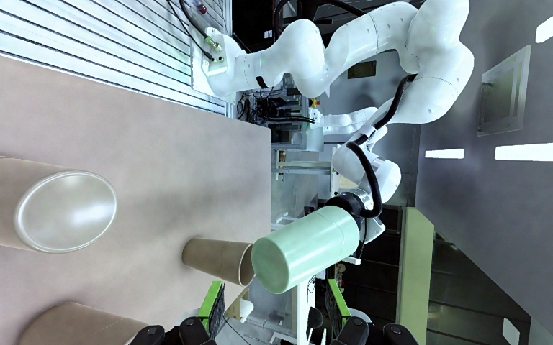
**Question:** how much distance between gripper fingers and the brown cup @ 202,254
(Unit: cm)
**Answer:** The brown cup @ 202,254 is 33.9 cm away.

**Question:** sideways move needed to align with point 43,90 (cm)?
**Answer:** Maybe 29.1 cm to the left.

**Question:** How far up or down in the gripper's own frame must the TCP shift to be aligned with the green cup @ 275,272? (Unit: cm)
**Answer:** The up/down move of the end effector in its own frame that lines it up with the green cup @ 275,272 is 2.9 cm down.

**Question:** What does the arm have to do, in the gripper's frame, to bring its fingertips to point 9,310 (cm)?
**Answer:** Should be 31.0 cm to the left, 7.3 cm down and 6.4 cm forward.

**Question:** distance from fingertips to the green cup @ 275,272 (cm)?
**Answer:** The green cup @ 275,272 is 7.5 cm away.

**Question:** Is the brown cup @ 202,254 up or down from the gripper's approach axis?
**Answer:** In the gripper's frame, the vertical direction toward the brown cup @ 202,254 is down.

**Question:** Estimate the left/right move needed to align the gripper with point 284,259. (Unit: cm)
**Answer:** Roughly 1.0 cm to the right.

